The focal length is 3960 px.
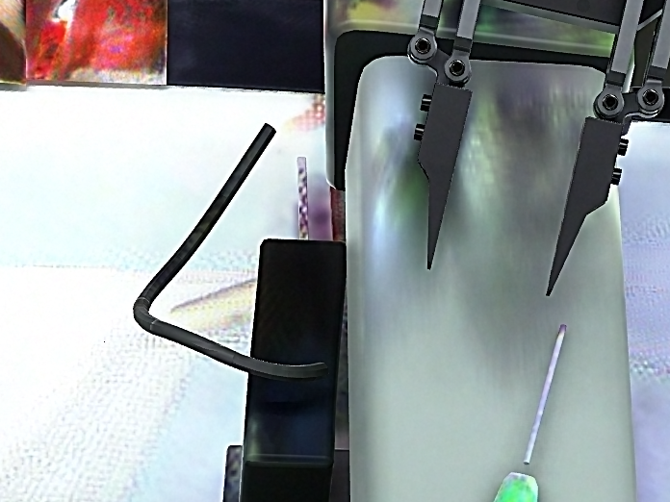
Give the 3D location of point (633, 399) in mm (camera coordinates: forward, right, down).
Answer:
(1645, 124, 62)

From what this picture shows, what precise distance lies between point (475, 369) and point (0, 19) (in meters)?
0.418

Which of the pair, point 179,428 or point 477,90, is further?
point 179,428

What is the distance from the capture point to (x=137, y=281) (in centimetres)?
165.3

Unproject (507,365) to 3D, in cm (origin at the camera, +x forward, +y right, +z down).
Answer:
(135.8, 5.9, 3.9)

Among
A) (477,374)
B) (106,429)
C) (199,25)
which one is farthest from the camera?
(199,25)

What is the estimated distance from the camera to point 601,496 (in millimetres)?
1333

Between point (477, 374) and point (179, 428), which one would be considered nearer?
point (477, 374)

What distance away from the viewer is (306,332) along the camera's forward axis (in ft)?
4.722

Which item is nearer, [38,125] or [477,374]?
[477,374]

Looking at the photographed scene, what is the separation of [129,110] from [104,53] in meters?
0.029

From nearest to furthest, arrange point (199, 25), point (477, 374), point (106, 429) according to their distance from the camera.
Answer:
1. point (477, 374)
2. point (106, 429)
3. point (199, 25)

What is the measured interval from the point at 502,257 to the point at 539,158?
0.045m

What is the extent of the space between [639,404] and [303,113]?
0.197 meters

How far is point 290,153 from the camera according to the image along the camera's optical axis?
169.7 cm

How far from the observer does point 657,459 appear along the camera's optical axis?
1.630 metres

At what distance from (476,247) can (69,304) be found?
30.5 cm

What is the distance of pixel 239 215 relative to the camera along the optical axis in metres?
1.677

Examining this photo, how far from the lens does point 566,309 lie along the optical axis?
1373 millimetres

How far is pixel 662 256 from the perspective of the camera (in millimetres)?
1686

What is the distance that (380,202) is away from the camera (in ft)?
4.572

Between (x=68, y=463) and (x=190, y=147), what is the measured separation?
16.6cm

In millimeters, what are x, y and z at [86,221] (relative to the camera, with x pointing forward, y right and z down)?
(1667, -105, -12)
